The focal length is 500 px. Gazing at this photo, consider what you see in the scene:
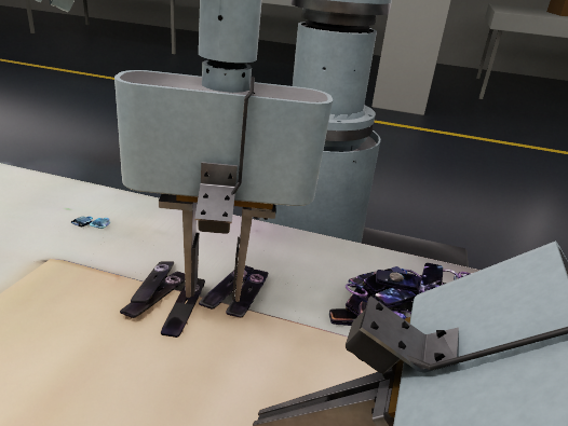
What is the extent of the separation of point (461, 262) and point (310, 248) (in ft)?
2.414

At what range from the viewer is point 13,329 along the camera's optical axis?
428 mm

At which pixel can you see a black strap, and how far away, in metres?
[256, 278], 0.530 metres

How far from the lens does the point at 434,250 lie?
4.089 ft

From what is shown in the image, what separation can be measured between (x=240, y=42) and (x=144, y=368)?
26.5 centimetres

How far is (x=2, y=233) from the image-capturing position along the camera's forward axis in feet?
1.910

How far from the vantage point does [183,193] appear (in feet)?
1.275

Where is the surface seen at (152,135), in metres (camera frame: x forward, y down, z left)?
(0.367, -0.056, 0.096)

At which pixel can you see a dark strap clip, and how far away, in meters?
(380,279), 0.501 meters

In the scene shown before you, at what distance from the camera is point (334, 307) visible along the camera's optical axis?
509 mm

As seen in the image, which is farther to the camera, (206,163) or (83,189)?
(83,189)

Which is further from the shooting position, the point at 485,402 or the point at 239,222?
the point at 239,222

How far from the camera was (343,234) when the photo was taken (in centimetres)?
71.3

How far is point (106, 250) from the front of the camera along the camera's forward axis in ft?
1.865

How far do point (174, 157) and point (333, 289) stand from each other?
24.7 cm

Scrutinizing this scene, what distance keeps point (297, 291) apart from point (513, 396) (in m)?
0.350

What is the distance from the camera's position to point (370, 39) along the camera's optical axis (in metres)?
0.634

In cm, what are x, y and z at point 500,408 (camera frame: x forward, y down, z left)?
(18.5, 7.4, -8.2)

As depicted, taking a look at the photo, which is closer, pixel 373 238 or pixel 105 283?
pixel 105 283
